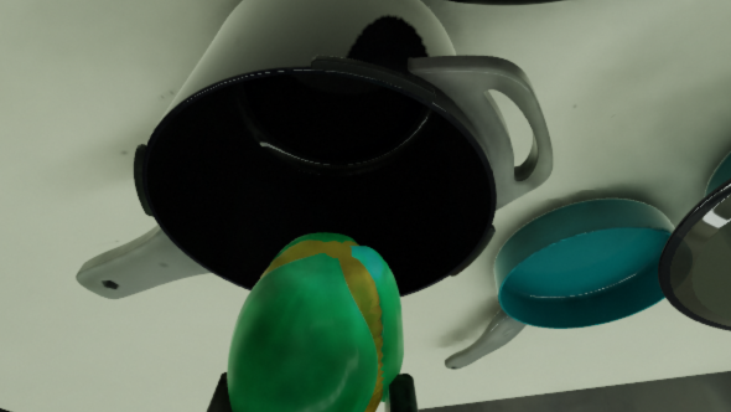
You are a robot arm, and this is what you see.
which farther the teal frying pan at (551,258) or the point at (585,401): point at (585,401)
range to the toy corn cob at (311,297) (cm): 8.3
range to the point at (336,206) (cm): 22.2
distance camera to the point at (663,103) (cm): 20.9
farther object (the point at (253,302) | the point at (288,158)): point at (288,158)
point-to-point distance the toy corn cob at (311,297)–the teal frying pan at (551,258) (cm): 25.2
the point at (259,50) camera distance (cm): 11.2
